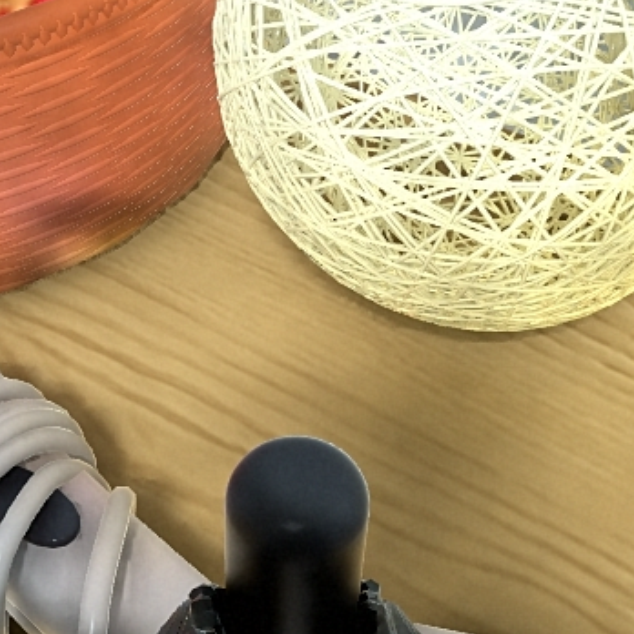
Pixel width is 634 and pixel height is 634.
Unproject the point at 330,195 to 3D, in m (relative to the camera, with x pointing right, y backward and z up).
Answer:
(0.004, -0.347, 0.035)

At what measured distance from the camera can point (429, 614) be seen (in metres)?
0.27

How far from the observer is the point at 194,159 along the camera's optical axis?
1.206 ft

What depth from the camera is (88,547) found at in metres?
0.24

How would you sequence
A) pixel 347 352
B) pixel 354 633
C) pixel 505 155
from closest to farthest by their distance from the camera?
1. pixel 354 633
2. pixel 347 352
3. pixel 505 155

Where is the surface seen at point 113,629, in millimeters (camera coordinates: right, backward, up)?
(-38, -228, -58)

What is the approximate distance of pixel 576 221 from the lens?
0.26m

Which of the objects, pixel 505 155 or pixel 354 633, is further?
pixel 505 155

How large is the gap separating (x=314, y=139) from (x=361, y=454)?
0.09m

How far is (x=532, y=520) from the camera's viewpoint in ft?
0.94

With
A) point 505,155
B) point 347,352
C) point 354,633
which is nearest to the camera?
point 354,633

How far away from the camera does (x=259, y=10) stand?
0.26 metres

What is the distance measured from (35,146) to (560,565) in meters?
0.16

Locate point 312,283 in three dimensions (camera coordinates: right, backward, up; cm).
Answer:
(-0.1, -34.8, 1.0)

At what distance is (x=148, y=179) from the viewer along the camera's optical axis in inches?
13.69

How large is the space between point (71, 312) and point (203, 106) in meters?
0.07

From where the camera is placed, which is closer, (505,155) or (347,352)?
(347,352)

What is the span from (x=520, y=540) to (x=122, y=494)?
0.315ft

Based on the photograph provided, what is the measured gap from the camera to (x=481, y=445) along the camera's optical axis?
0.996 ft

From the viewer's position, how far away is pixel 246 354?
32.7cm

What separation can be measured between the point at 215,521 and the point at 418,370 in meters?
0.07

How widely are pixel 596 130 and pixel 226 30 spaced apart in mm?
88
